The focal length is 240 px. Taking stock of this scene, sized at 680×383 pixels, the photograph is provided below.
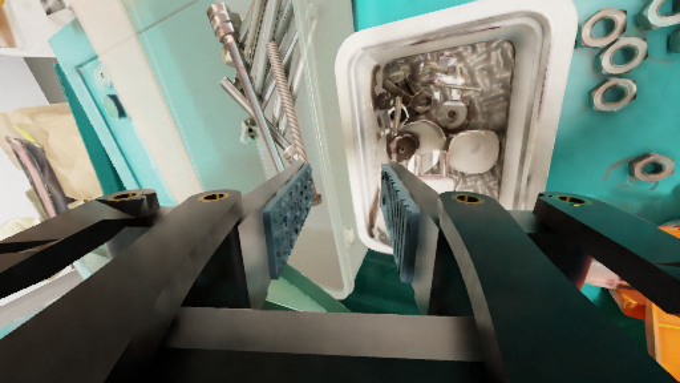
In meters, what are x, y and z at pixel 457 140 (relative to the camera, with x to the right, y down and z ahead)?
(0.081, -0.035, 0.163)

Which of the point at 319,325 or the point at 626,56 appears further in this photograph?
the point at 626,56

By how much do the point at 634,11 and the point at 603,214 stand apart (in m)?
0.166

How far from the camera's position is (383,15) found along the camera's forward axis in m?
0.172

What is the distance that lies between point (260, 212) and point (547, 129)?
0.141m

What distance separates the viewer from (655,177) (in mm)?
138

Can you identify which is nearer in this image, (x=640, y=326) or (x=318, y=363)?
(x=318, y=363)

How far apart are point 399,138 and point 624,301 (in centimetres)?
18.5

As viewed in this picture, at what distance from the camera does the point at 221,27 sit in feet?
0.636

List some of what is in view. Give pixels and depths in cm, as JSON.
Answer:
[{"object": "pale rounded disc", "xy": [474, 154], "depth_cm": 16.2}, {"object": "long bolt", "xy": [225, 25], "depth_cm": 19.5}, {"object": "hex nut", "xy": [640, 53], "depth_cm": 12.2}, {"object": "bolts", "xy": [260, 83], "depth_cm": 20.9}]

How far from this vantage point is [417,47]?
0.143 meters

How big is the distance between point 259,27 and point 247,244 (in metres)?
0.204

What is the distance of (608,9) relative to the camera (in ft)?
0.397

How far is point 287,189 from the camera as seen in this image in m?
0.077

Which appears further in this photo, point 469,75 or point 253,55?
point 253,55

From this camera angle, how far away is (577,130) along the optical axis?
5.94 inches

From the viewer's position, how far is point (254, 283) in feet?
0.185

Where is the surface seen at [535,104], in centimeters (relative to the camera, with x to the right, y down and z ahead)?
(9.9, -4.4, 12.0)
